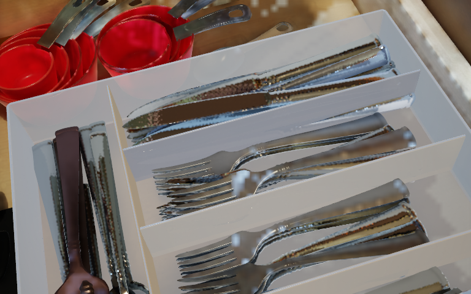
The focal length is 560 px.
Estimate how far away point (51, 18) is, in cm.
54.2
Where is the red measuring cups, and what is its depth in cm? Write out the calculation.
Pixel: (139, 48)
Edge pixels: (98, 54), (169, 36)
Size in pixels = sqrt((169 - 98)^2 + (54 - 36)^2) = 73 px
True size: about 6.4 cm
Depth = focal length * true size / size in pixels = 560 * 6.4 / 73 = 49.1 cm
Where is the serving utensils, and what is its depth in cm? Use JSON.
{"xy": [69, 168], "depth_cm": 44.4}
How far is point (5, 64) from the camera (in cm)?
48.8
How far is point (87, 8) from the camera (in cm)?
51.0
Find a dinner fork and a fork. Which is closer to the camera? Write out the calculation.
Dinner fork: pixel (376, 120), depth: about 46.4 cm
Fork: pixel (240, 183), depth: about 41.8 cm
Comparison: 41.8 < 46.4
Answer: fork
